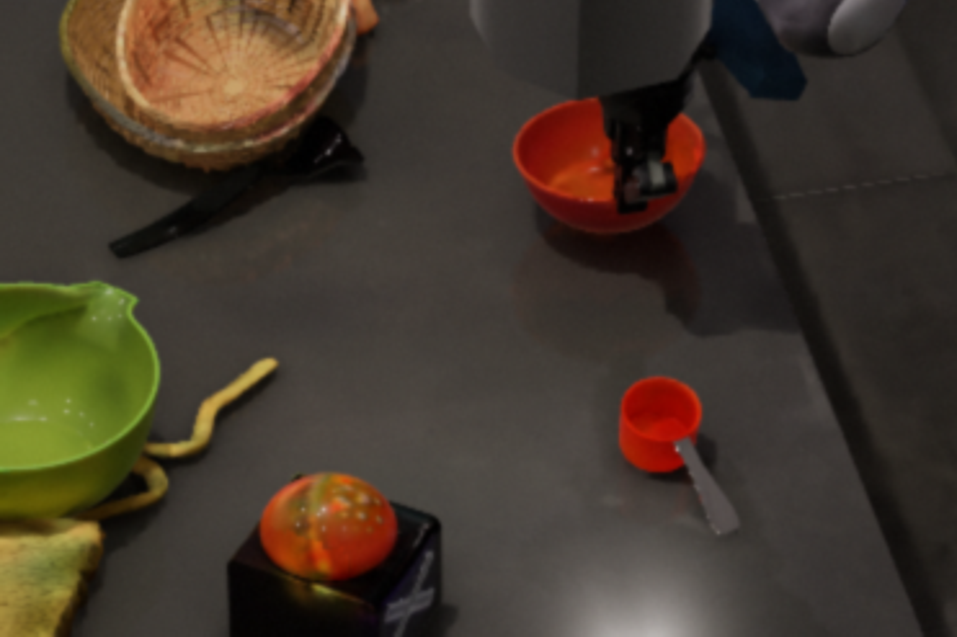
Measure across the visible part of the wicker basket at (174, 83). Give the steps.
Real size ≈ 16.6 cm
Edges: (116, 34), (343, 34)
Size in the image = 343 - 116 = 227 px
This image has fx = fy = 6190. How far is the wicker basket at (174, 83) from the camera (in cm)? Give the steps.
Depth = focal length * real size / size in the image = 6190 * 16.6 / 227 = 452.7 cm
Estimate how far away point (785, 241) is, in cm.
586.8
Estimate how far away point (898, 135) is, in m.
5.996
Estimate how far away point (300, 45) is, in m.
4.591
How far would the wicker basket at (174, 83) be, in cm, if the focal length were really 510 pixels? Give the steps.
Depth = focal length * real size / size in the image = 510 * 16.6 / 227 = 37.3 cm
